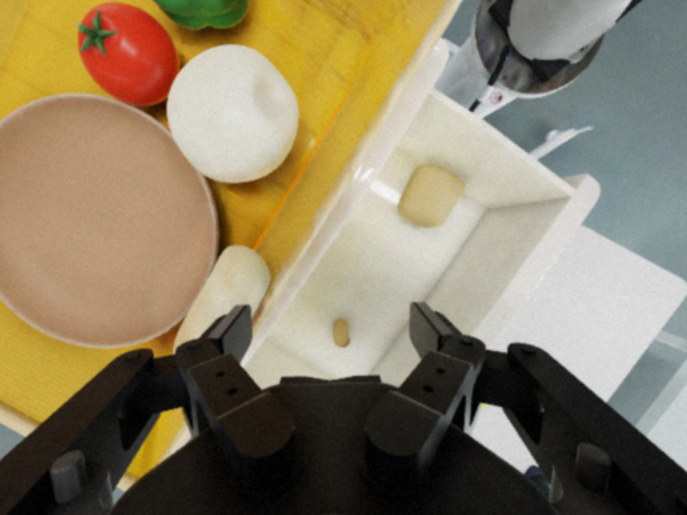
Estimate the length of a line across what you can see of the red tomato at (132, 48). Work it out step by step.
Real size ≈ 5.8 cm
Opposite edges: (97, 84), (158, 22)
Size in the image = √((158 - 97)² + (84 - 22)²) = 87 px
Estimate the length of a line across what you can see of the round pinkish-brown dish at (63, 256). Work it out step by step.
Real size ≈ 19.9 cm
Opposite edges: (28, 324), (149, 115)
Size in the image = √((149 - 28)² + (324 - 115)²) = 241 px
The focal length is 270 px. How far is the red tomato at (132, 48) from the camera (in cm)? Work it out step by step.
Depth = focal length · real size / size in the image = 270 · 5.8 / 87 = 18.0 cm
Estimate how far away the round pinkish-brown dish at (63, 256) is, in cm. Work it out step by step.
Depth = focal length · real size / size in the image = 270 · 19.9 / 241 = 22.3 cm
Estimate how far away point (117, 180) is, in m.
0.223
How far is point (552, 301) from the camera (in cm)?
56.6
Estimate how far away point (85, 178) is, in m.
0.224
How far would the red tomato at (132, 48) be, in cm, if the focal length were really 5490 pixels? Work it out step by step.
Depth = focal length · real size / size in the image = 5490 · 5.8 / 87 = 366.0 cm
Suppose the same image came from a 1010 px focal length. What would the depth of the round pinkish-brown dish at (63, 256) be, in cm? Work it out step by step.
Depth = focal length · real size / size in the image = 1010 · 19.9 / 241 = 83.4 cm
